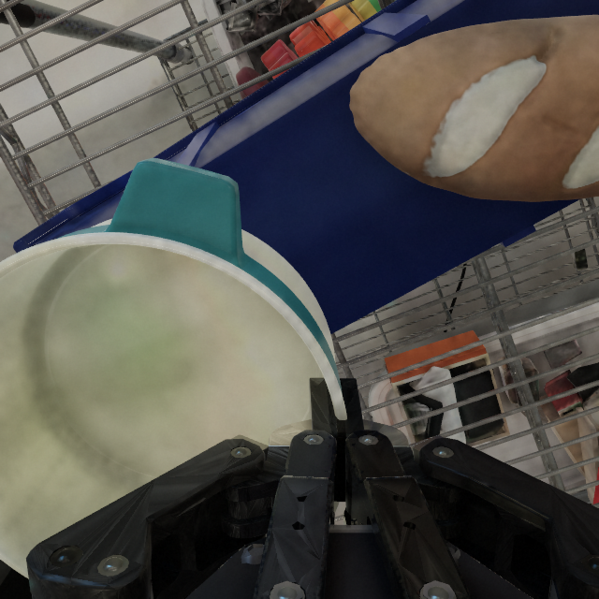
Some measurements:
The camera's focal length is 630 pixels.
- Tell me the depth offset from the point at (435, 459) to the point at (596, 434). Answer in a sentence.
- From the camera, the point at (596, 434) is more distant than the point at (435, 459) by 30.5 centimetres.
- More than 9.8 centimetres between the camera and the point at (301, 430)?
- Yes.
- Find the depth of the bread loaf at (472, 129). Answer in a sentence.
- From the viewpoint of this photo, the bread loaf at (472, 129) is 21.6 centimetres away.
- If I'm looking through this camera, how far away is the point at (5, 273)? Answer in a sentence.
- Seen from the camera, the point at (5, 273) lies at a depth of 16.9 centimetres.
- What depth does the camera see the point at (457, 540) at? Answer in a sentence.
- From the viewpoint of this photo, the point at (457, 540) is 15.7 centimetres away.
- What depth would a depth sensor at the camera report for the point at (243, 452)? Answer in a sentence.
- The range from the camera to the point at (243, 452) is 15.3 centimetres.
